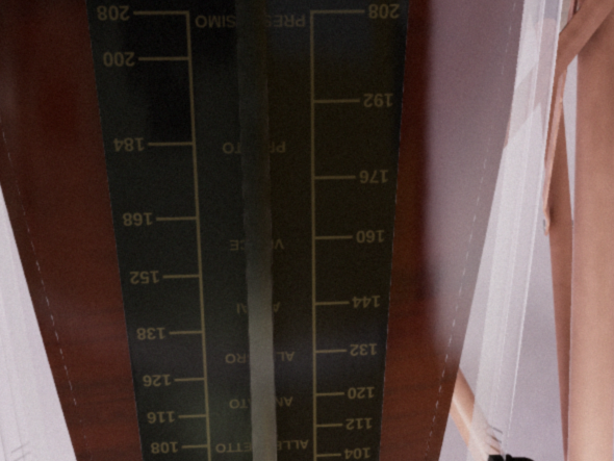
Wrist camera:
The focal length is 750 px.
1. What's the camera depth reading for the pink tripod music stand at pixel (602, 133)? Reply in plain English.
The distance from the camera to the pink tripod music stand at pixel (602, 133) is 304 mm.
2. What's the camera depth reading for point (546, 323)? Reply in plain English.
The distance from the camera to point (546, 323) is 688 mm.
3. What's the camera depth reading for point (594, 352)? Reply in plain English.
The distance from the camera to point (594, 352) is 314 mm.
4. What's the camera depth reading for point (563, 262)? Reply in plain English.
The distance from the camera to point (563, 262) is 396 mm.
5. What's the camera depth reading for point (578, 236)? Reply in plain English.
The distance from the camera to point (578, 236) is 315 mm.
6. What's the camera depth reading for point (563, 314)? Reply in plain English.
The distance from the camera to point (563, 314) is 387 mm.
